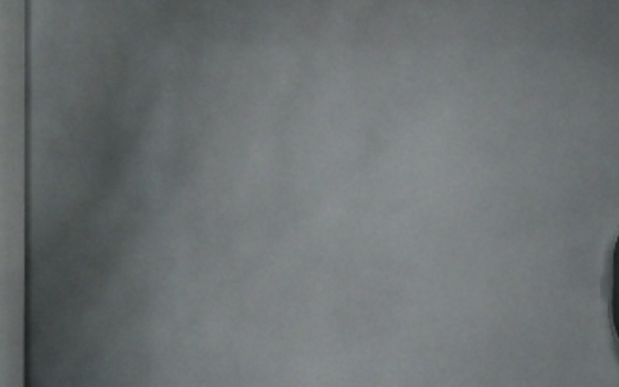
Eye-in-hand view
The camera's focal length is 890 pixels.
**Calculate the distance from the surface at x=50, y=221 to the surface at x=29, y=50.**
Around 2.1 cm

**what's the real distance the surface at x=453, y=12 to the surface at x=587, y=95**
Around 1.9 cm

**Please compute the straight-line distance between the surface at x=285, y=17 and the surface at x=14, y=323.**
Around 5.9 cm

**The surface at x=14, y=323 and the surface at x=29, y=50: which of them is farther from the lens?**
The surface at x=14, y=323

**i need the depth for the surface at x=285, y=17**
Around 10.6 cm

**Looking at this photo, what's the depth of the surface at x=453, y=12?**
Around 10.6 cm

